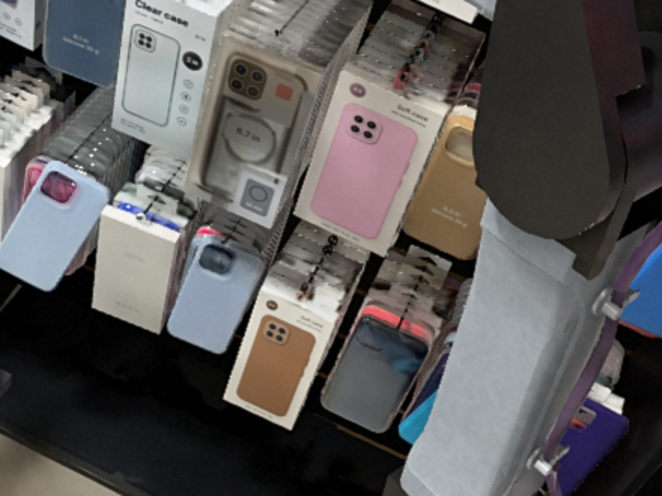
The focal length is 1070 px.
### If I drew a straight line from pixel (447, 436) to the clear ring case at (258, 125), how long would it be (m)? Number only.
0.540

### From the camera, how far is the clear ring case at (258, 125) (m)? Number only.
1.015

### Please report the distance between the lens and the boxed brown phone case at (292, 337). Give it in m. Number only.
1.187

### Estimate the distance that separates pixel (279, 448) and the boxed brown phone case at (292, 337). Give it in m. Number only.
0.503

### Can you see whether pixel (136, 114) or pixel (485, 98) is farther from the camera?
pixel (136, 114)

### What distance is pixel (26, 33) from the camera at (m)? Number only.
1.150

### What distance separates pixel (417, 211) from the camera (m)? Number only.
1.039

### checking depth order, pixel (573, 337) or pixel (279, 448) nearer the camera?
pixel (573, 337)

